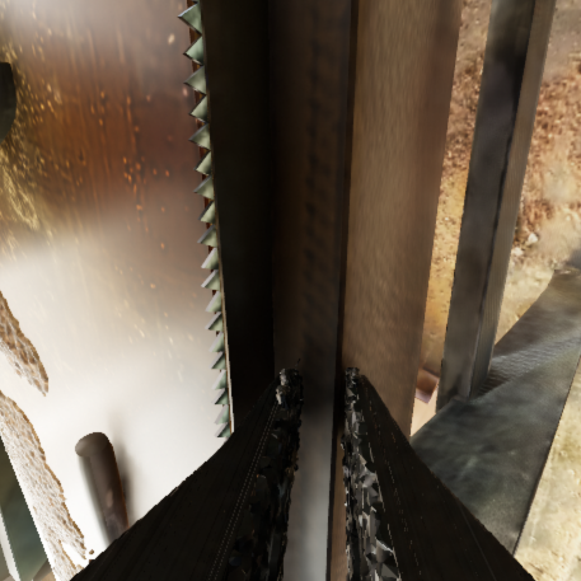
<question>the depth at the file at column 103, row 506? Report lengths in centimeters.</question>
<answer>That's 23.1 centimeters.</answer>
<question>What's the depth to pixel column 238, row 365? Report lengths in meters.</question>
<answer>Looks like 0.097 meters.</answer>
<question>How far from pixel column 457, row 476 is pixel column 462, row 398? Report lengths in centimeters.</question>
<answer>Around 10.2 centimeters, point to point.</answer>
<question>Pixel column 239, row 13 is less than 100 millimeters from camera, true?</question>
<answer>yes</answer>
